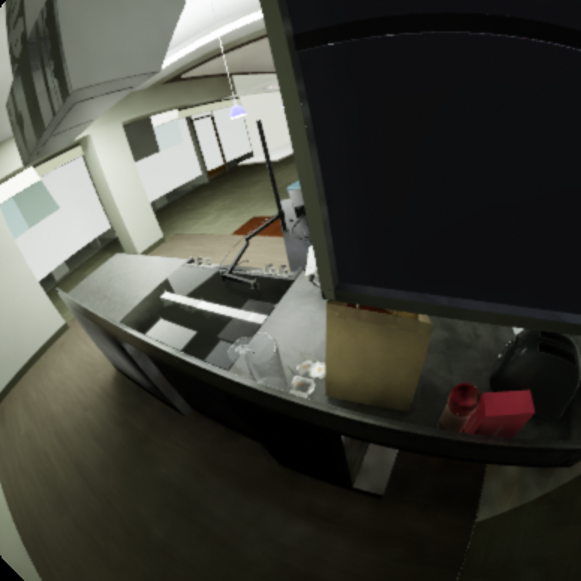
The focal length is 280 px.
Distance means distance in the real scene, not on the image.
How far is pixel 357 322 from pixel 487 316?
308mm

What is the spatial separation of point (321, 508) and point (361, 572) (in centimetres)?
41.7

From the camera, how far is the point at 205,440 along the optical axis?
5.180ft

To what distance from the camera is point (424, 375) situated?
72.5cm

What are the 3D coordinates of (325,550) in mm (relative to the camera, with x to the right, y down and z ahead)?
(148, 1253, 944)

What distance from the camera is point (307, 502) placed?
46.25 inches

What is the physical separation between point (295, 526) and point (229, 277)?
1297 millimetres

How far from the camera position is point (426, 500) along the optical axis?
1.02 m

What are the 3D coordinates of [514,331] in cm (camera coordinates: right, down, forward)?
(74.1, 14.5, 72.4)

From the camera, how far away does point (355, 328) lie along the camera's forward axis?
0.57m

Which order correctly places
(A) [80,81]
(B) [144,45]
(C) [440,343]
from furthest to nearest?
1. (C) [440,343]
2. (B) [144,45]
3. (A) [80,81]

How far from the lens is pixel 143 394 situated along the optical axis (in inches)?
77.50

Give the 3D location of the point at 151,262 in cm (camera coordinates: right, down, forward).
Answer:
(-95.8, -18.5, 178.4)

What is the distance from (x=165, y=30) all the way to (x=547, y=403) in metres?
1.38

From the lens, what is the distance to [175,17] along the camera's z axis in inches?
18.29

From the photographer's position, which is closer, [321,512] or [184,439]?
[321,512]

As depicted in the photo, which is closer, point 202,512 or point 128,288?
point 202,512

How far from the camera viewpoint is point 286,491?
1243mm

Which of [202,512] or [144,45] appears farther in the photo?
[202,512]

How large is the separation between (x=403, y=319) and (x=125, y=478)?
201.1 centimetres

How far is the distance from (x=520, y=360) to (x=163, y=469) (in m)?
1.92

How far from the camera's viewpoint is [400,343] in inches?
20.98

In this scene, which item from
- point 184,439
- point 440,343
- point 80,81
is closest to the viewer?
point 80,81
